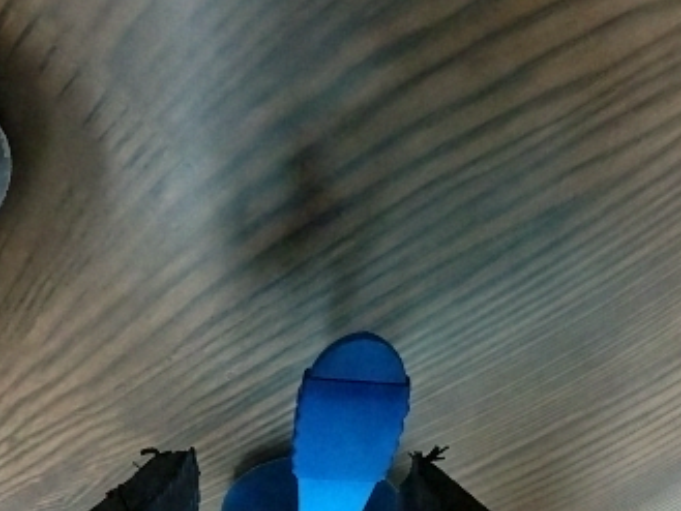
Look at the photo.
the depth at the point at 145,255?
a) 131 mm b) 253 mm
a)
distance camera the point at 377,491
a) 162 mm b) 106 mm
a)
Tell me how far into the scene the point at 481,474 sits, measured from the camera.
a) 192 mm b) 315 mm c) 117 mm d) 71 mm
a)
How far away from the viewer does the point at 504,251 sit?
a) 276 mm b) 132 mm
b)
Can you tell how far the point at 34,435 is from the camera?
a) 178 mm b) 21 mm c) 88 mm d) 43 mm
a)
